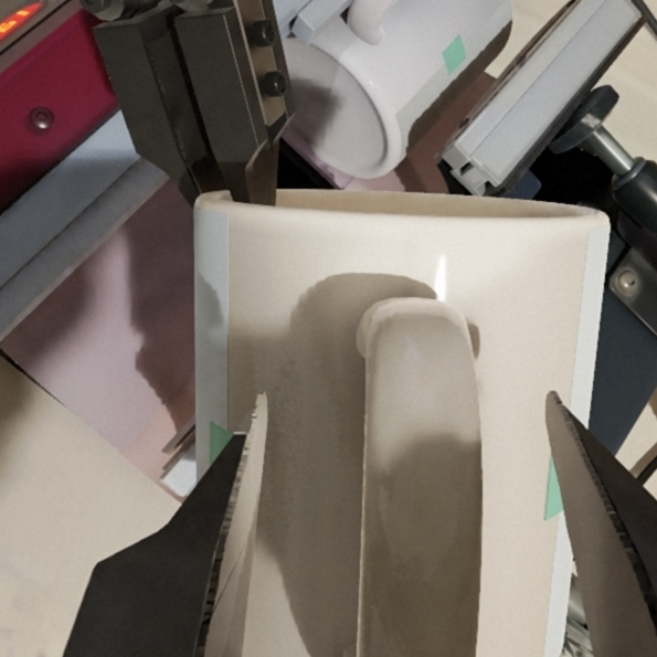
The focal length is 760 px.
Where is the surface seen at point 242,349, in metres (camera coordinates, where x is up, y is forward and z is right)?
(-0.004, 0.135, -0.015)

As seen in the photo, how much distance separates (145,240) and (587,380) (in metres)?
0.25

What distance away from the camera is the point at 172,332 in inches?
13.72

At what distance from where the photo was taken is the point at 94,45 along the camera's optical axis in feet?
0.85

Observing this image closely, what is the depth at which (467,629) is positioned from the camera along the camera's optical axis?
0.09 meters

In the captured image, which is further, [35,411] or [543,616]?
[35,411]

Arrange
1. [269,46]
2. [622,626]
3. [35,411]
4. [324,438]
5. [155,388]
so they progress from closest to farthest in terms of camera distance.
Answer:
[622,626] < [324,438] < [269,46] < [155,388] < [35,411]

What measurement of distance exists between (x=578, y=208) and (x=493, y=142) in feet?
0.47

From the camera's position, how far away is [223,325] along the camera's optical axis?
0.14 meters

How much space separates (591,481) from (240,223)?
0.07 m

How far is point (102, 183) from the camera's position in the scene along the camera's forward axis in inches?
9.91

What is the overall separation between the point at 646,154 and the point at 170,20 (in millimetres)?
446

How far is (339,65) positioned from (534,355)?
0.23m

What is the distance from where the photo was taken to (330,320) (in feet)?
0.41

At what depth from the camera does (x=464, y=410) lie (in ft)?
0.30

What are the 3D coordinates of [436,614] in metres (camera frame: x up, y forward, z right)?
(-0.033, 0.087, 0.012)

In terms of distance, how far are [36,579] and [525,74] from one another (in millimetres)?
315

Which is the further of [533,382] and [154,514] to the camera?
[154,514]

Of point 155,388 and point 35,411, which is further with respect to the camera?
point 35,411

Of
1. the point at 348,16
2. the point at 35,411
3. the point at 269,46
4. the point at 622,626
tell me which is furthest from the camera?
the point at 35,411

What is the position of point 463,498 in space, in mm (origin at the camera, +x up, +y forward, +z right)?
(-20, 88, 16)

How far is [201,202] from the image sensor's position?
0.470ft

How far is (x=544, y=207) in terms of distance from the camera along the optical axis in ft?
0.57
